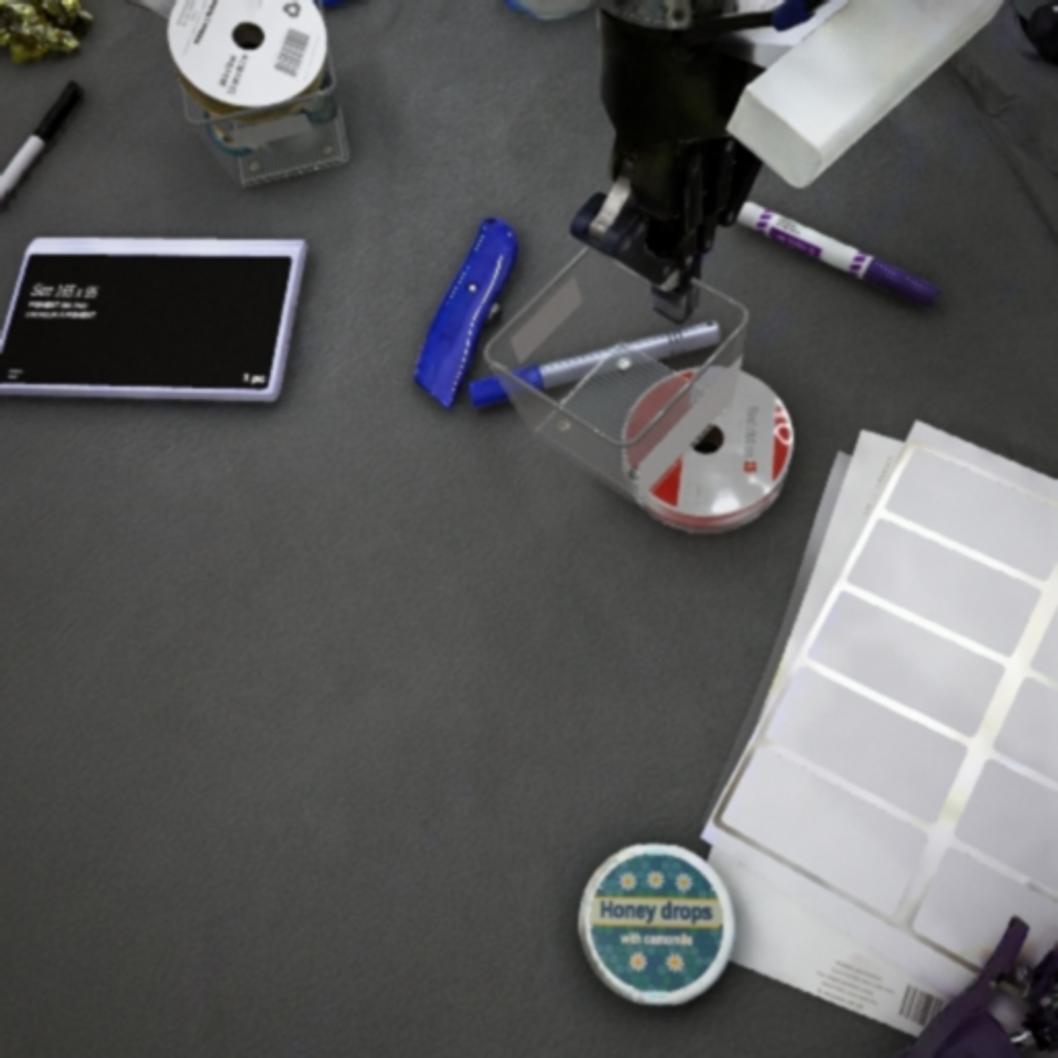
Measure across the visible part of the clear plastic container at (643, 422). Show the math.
Actual size ≈ 11.4 cm
Edge pixels: (545, 285), (706, 432)
Size in pixels = √((706 − 545)² + (432 − 285)²) = 218 px
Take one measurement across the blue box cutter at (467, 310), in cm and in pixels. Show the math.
Actual size ≈ 3.3 cm
Edge pixels: (444, 299), (489, 321)
Size in pixels = √((489 − 444)² + (321 − 299)²) = 50 px
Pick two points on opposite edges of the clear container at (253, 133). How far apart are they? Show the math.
Actual size ≈ 9.3 cm
Edge pixels: (196, 130), (338, 96)
Size in pixels = √((338 − 196)² + (130 − 96)²) = 146 px
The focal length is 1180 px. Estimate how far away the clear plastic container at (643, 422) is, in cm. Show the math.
Depth = focal length × actual size ÷ size in pixels = 1180 × 11.4 ÷ 218 = 61.7 cm
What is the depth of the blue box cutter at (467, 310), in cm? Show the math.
Depth = focal length × actual size ÷ size in pixels = 1180 × 3.3 ÷ 50 = 77.9 cm
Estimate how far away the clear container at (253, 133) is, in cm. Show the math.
Depth = focal length × actual size ÷ size in pixels = 1180 × 9.3 ÷ 146 = 75.2 cm
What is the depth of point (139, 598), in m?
0.712
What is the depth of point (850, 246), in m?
0.741
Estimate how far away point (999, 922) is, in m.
0.589
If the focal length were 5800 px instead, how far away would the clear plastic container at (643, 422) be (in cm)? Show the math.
Depth = focal length × actual size ÷ size in pixels = 5800 × 11.4 ÷ 218 = 303.3 cm
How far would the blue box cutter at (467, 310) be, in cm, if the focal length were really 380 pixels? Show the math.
Depth = focal length × actual size ÷ size in pixels = 380 × 3.3 ÷ 50 = 25.1 cm
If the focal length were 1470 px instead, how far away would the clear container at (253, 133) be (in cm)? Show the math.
Depth = focal length × actual size ÷ size in pixels = 1470 × 9.3 ÷ 146 = 93.6 cm
